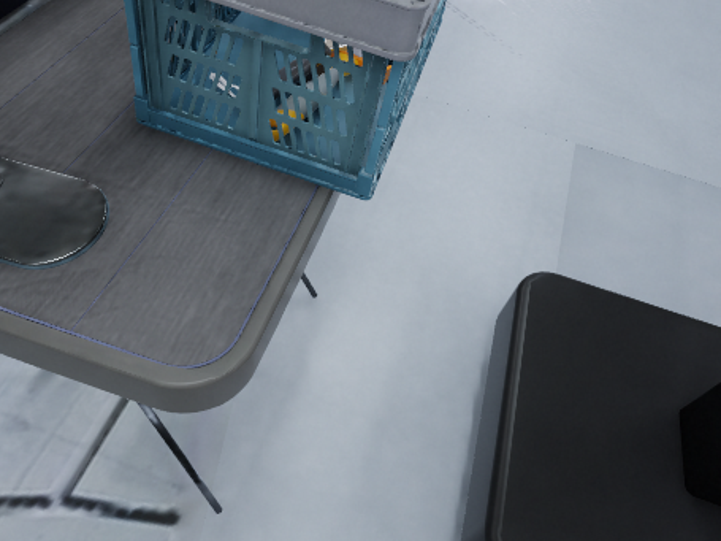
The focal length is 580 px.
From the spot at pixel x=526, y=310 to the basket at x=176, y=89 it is 78 cm.
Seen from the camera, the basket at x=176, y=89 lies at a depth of 46 cm.
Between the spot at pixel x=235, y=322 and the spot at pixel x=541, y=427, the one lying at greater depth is the spot at pixel x=541, y=427.
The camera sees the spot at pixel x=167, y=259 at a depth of 36 cm.
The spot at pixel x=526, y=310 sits 106 cm from the camera.
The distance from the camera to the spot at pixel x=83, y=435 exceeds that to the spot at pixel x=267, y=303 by 62 cm.
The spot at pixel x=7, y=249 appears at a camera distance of 34 cm.
